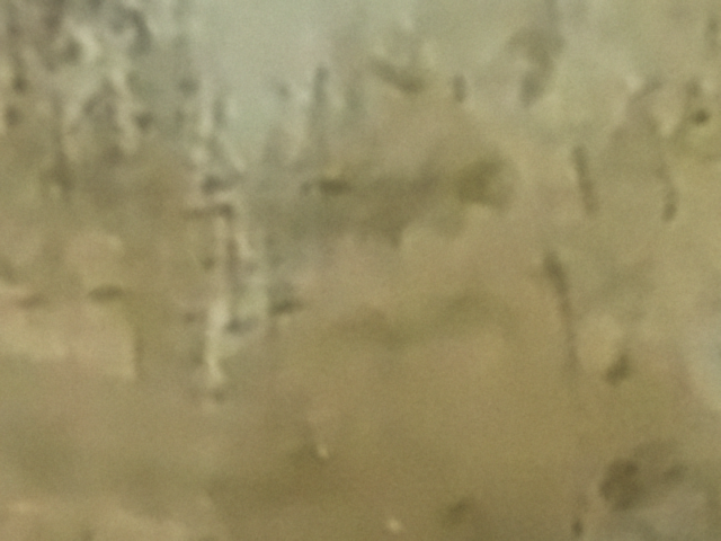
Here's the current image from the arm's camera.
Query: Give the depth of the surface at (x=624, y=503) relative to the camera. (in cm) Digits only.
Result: 6.1
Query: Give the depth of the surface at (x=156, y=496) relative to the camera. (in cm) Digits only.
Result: 6.0
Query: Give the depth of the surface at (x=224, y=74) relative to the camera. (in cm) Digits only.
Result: 5.4
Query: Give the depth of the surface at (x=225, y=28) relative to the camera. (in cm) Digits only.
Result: 5.3
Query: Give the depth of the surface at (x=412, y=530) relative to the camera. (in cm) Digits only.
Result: 6.1
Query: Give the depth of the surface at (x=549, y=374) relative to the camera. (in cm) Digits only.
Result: 5.9
